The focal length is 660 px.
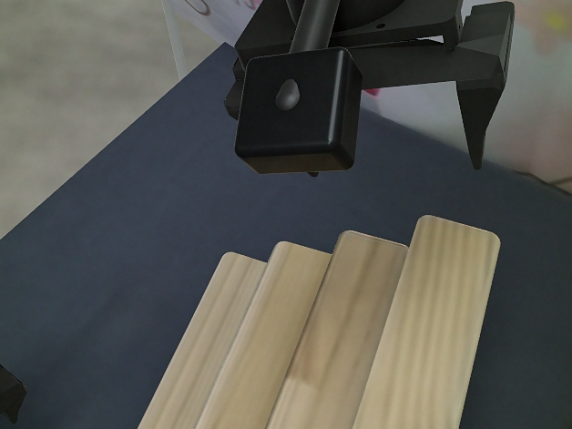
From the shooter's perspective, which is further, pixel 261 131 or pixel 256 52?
pixel 256 52

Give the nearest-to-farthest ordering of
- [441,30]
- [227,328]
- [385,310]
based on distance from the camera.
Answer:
[441,30]
[385,310]
[227,328]

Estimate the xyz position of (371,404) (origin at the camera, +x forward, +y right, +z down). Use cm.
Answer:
(38.4, 4.9, 11.0)

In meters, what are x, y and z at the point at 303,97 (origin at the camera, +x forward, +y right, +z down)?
(0.239, 0.006, -0.042)

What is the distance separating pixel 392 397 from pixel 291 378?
82 millimetres

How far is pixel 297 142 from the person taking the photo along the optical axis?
23.4 cm

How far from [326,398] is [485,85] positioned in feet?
0.787

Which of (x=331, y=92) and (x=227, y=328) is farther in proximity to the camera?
(x=227, y=328)

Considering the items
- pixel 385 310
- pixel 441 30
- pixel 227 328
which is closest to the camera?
pixel 441 30

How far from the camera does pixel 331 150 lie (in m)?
0.231

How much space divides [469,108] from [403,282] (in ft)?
0.520

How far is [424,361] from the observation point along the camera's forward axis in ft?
1.304

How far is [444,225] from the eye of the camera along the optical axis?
0.451m

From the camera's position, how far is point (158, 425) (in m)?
0.521

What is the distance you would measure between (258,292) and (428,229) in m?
0.153

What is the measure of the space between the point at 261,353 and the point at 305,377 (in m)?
0.066

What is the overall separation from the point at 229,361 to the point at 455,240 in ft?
0.624

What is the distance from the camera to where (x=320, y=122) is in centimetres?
23.3

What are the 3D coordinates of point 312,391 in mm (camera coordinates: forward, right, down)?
(438, 18, 116)

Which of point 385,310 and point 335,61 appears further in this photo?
point 385,310

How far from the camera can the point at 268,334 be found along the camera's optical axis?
510 mm

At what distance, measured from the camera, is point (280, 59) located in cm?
24.9

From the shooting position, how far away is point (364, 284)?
0.480 meters
